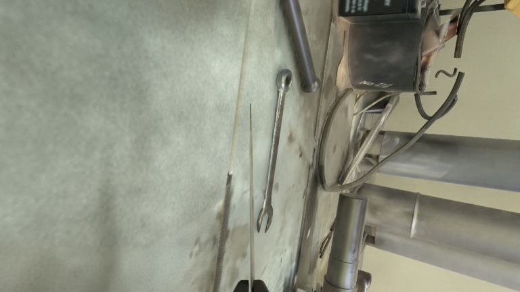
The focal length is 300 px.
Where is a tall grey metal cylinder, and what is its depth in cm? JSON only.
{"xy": [496, 243], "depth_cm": 51.3}
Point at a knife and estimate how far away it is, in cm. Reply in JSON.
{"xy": [251, 178], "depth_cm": 8.8}
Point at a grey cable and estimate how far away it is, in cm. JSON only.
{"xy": [449, 103], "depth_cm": 49.7}
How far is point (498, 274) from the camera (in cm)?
56.9
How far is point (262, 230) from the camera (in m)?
0.319
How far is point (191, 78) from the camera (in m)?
0.200
